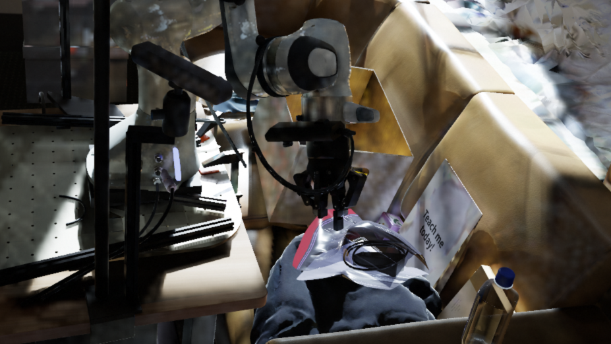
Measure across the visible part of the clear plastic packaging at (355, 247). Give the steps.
Physical span ~ 19.9 cm
Edge pixels: (300, 241), (422, 255)
Apparent span = sqrt((422 - 300)**2 + (255 - 241)**2) = 123 px
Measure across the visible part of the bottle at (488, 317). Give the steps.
Physical span ~ 6.6 cm
Edge pixels: (470, 310), (508, 325)
Apparent span = sqrt((508 - 470)**2 + (325 - 310)**2) = 41 px
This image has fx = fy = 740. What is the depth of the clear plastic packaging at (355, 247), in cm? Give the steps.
Depth = focal length * physical span / apparent span = 740 * 19.9 / 123 = 119.7 cm
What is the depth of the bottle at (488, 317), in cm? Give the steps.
Depth = focal length * physical span / apparent span = 740 * 6.6 / 41 = 119.1 cm
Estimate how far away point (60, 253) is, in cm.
130.4
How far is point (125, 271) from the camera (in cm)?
121.2
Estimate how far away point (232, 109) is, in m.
2.357
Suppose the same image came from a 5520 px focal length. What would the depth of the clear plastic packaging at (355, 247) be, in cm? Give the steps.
Depth = focal length * physical span / apparent span = 5520 * 19.9 / 123 = 893.1 cm
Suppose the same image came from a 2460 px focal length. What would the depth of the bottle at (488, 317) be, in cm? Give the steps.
Depth = focal length * physical span / apparent span = 2460 * 6.6 / 41 = 396.0 cm
